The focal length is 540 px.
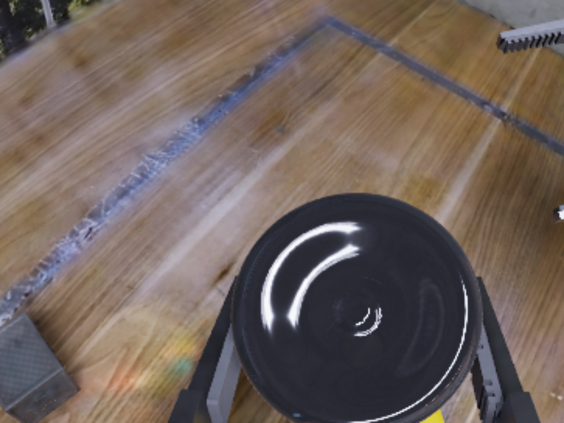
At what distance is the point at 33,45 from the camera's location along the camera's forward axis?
1.950 feet

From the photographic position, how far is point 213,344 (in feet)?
0.489

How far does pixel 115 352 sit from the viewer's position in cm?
40.9

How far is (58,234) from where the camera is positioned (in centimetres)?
46.1

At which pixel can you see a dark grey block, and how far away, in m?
(34, 380), 0.335 m

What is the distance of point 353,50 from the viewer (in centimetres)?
66.1

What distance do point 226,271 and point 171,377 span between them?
0.346ft

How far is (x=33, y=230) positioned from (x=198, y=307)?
0.555 feet

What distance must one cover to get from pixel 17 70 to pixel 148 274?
1.026ft

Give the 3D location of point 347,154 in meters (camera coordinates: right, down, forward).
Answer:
(0.068, -0.059, 0.557)

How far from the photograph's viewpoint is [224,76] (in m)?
0.602

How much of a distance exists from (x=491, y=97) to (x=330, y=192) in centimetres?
28.5

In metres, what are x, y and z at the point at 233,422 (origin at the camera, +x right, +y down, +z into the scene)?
(-0.040, 0.161, 0.390)

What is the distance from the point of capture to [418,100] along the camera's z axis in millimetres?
622

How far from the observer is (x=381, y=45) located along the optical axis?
67.6cm
